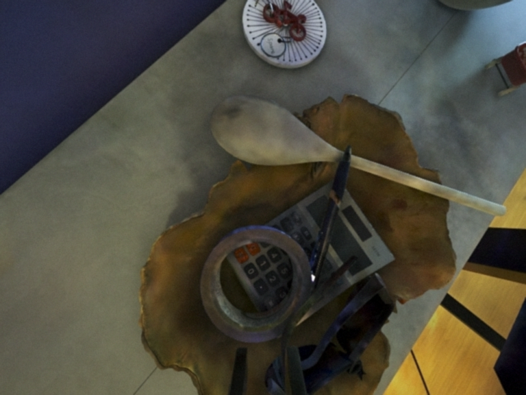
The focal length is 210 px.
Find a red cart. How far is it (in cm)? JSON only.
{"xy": [516, 56], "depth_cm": 25.9}
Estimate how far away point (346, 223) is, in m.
0.21
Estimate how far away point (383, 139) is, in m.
0.22
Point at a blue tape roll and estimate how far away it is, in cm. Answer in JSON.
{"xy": [268, 322], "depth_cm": 18.1}
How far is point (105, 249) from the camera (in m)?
0.21
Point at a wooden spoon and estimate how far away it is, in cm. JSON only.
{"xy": [244, 127], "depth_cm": 19.2}
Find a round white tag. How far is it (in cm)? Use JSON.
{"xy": [276, 42], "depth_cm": 24.6}
